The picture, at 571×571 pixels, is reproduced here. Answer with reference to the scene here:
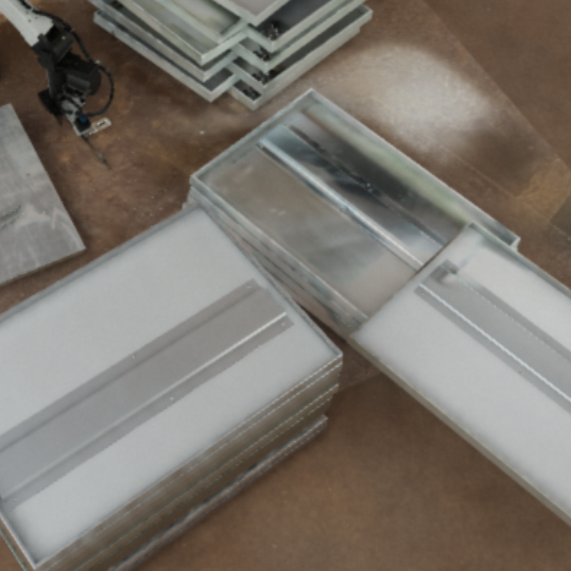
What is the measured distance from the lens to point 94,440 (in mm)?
1658

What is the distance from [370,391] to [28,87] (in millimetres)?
1157

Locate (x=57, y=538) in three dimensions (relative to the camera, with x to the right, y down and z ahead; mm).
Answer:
(-357, 394, 1566)

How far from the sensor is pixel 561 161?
250.5 cm

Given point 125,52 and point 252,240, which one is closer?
point 252,240

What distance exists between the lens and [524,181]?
2.459 metres

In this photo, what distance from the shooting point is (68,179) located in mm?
2333

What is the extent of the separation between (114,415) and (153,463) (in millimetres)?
106

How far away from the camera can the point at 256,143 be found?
234.3cm

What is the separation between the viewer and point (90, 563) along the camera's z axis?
1.644 metres

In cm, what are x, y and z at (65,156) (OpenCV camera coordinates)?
(-52.9, -30.9, 237.0)

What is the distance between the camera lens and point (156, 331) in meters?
1.779

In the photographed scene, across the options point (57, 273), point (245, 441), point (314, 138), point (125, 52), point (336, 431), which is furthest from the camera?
point (125, 52)

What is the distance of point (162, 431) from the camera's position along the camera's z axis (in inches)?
66.07

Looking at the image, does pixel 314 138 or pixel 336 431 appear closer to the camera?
pixel 336 431

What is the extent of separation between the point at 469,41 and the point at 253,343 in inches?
52.12

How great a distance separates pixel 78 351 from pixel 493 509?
0.867 m

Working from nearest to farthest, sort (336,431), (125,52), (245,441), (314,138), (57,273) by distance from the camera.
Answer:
(245,441) → (336,431) → (57,273) → (314,138) → (125,52)

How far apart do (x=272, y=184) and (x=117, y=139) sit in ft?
1.386

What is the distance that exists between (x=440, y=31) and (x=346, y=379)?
111.4 centimetres

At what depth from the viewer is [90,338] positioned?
5.771 feet

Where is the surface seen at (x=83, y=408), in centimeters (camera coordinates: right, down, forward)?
(-34.1, 20.7, 168.0)

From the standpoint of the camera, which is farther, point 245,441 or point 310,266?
point 310,266
